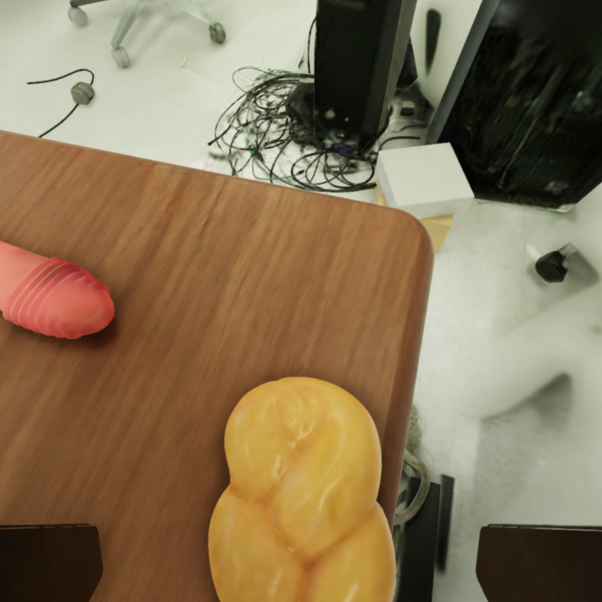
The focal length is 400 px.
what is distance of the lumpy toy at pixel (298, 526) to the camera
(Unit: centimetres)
7.9 cm
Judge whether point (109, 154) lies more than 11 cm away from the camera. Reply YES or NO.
YES
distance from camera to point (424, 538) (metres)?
0.734 m
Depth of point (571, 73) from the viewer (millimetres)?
775 mm
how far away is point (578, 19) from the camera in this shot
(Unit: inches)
27.4 in
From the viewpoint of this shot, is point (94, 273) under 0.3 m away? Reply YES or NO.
YES
